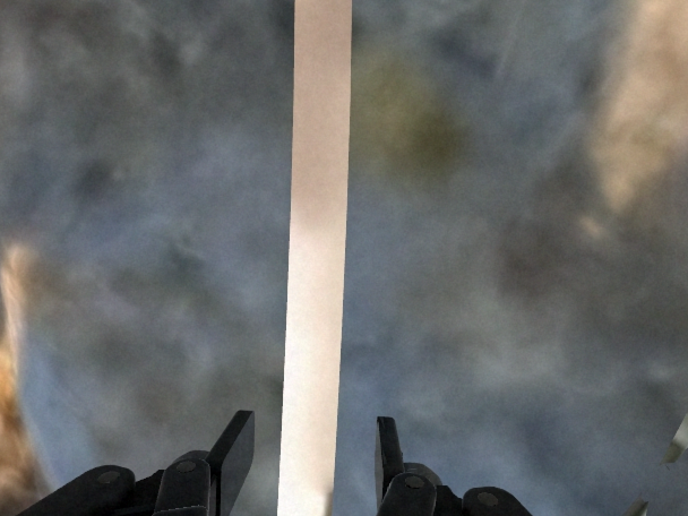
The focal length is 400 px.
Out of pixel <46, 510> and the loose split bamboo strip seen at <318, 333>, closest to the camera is pixel <46, 510>.
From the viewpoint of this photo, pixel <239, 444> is 135 mm away.
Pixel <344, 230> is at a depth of 158 mm.
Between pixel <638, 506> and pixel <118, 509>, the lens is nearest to pixel <118, 509>.
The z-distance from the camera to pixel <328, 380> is 159 mm.
